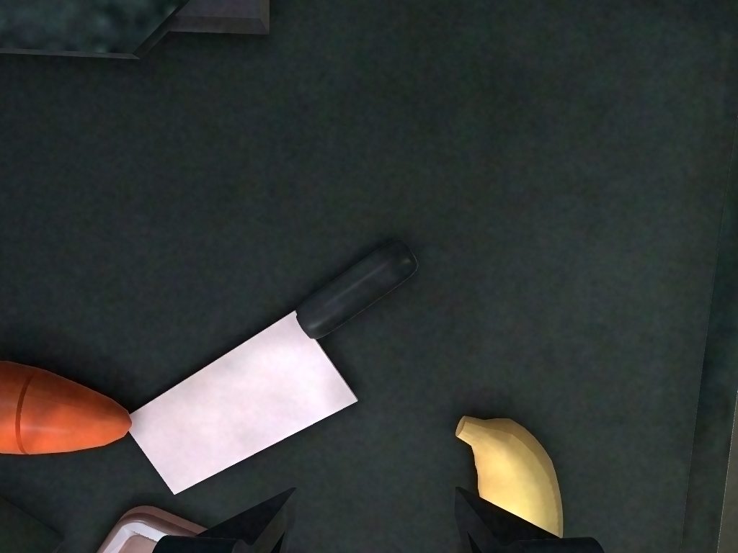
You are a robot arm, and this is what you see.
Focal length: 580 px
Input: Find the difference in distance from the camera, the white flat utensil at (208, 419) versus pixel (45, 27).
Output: The white flat utensil at (208, 419) is 6 cm farther back.
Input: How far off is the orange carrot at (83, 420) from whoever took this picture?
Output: Depth: 26 cm.
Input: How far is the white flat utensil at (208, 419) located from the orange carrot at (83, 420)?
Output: approx 5 cm
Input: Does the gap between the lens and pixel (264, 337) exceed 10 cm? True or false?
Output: True
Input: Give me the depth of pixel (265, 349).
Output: Roughly 27 cm from the viewpoint.
